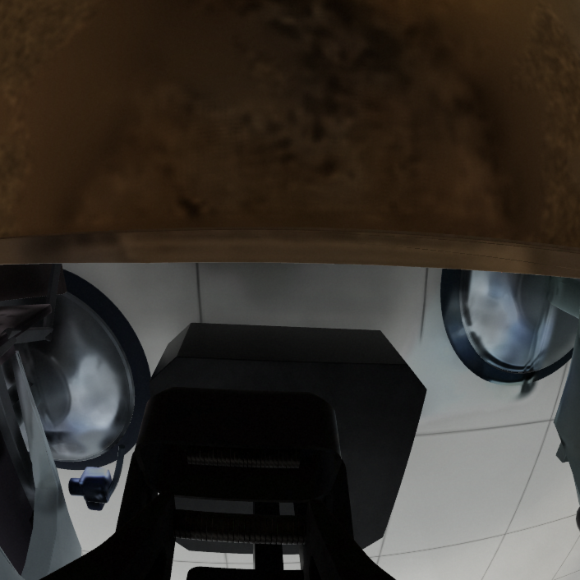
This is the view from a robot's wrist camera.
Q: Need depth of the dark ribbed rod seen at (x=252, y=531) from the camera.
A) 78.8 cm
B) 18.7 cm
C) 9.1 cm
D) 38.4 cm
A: C)
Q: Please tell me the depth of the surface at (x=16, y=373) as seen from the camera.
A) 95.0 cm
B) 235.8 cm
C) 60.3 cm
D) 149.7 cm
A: C)
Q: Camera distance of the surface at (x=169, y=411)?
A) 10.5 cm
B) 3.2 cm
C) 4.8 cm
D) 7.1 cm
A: A)
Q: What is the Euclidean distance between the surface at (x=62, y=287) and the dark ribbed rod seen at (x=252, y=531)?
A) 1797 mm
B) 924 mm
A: B)
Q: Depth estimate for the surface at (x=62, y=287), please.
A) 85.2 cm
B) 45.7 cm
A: A)
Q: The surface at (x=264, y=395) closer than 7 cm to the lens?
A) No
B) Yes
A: A)
